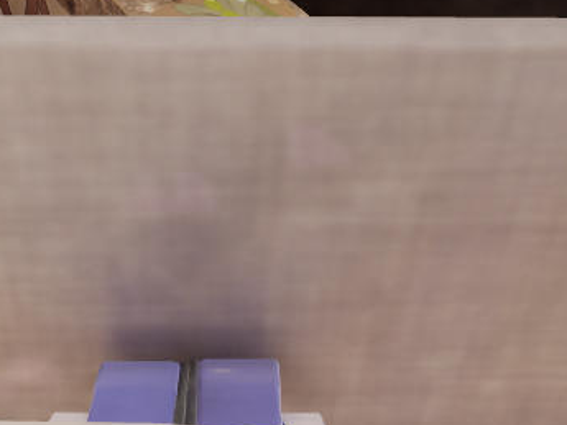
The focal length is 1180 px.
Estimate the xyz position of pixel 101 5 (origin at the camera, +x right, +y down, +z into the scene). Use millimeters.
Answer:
(-38, -43, 243)

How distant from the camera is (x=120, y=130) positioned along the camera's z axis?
5.00 inches

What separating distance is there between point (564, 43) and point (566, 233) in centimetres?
3.1

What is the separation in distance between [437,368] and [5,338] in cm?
6.0

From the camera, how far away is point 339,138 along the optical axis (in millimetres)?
130

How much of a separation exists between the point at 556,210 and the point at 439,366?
0.035 m

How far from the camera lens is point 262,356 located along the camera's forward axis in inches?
6.41

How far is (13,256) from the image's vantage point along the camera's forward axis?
0.143m

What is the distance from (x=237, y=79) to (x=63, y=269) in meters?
0.039

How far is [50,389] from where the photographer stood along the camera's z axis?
167 millimetres

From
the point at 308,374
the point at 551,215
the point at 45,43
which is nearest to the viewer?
the point at 45,43

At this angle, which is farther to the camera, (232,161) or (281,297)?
(281,297)

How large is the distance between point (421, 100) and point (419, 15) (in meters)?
0.310

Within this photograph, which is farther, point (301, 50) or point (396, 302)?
point (396, 302)

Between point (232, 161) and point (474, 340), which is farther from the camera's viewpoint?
point (474, 340)

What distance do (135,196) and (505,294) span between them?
5.1 centimetres

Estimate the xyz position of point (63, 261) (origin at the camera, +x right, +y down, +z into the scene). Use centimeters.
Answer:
(-2.7, 0.6, 14.4)

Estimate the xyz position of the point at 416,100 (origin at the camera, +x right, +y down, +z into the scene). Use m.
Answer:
(0.014, -0.012, 0.126)

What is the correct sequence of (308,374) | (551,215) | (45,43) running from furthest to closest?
(308,374) → (551,215) → (45,43)

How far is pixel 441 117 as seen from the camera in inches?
5.04

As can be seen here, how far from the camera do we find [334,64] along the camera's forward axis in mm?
121

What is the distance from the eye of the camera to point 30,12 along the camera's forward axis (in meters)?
0.282

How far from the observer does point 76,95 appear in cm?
12.3
